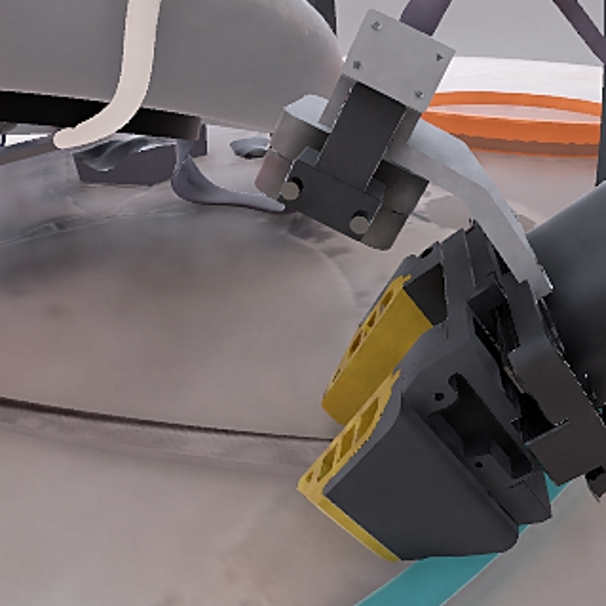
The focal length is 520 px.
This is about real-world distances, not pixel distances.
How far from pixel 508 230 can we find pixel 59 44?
0.446ft

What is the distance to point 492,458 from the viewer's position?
11.9cm

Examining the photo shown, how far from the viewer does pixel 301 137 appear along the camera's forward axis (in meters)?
0.123

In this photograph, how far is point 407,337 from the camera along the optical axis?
7.28 inches

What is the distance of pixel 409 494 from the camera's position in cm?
12.5

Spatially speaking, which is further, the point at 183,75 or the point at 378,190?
the point at 183,75

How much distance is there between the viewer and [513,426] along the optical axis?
114 mm

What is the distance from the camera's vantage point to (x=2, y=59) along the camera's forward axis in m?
0.128

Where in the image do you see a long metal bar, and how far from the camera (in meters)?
(151, 432), 0.208 meters

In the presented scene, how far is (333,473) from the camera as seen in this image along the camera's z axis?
13.7 centimetres

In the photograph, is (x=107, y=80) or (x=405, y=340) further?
(x=405, y=340)

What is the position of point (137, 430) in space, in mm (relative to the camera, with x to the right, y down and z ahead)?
(-70, 54, 209)

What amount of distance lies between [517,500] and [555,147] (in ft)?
2.108

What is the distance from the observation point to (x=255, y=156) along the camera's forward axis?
0.717 m

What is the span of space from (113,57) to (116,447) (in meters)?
0.150

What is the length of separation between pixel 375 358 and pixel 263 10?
0.441ft

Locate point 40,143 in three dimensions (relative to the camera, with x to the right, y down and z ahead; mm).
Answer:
(-269, -160, 469)

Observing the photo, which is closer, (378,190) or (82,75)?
(378,190)
